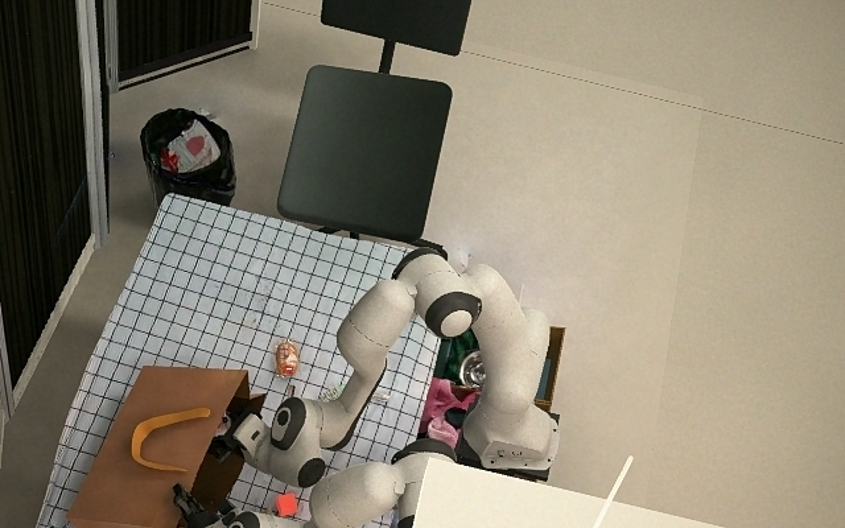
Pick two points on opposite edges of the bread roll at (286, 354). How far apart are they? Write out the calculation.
Physical size ≈ 9.9 cm
Opposite edges: (284, 337), (289, 377)
Size in the image = √((289 − 284)² + (377 − 337)²) = 40 px
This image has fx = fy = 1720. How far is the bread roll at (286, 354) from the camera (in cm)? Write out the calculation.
Distance = focal length × physical size ÷ size in the image = 1720 × 9.9 ÷ 40 = 425.7 cm
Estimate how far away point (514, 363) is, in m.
3.61
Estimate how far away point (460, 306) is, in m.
3.40
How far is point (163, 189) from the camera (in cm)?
483.4
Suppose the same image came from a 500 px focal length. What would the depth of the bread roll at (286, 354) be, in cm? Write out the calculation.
Distance = focal length × physical size ÷ size in the image = 500 × 9.9 ÷ 40 = 123.8 cm
